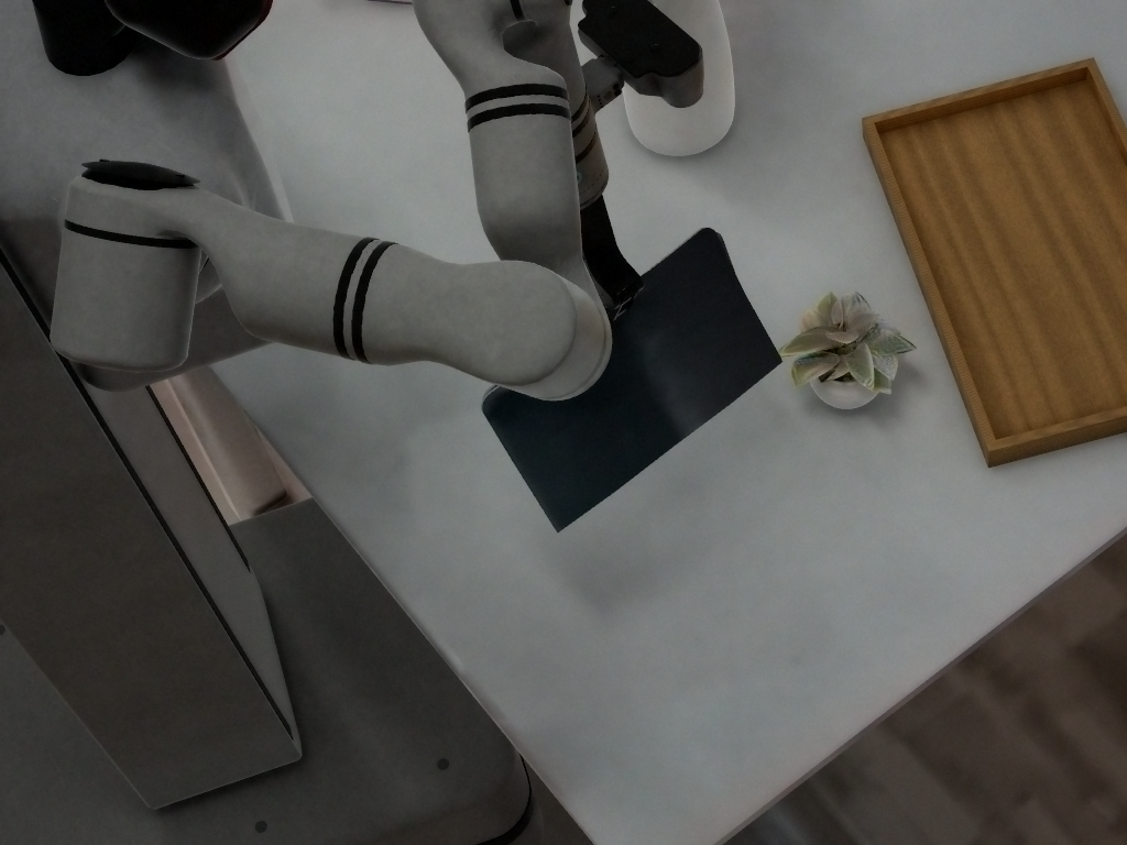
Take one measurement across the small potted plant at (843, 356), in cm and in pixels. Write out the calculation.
Actual size ~ 7.9 cm
Endpoints: (817, 395), (875, 311)
Size in pixels = sqrt((875 - 817)**2 + (395 - 311)**2) = 102 px
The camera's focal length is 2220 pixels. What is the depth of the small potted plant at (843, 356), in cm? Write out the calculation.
Distance from the camera = focal length * actual size / size in pixels = 2220 * 7.9 / 102 = 171.9 cm
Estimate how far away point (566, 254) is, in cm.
124.9
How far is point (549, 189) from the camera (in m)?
1.224
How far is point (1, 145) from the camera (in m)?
1.432
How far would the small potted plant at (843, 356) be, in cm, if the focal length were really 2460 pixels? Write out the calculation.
Distance from the camera = focal length * actual size / size in pixels = 2460 * 7.9 / 102 = 190.5 cm
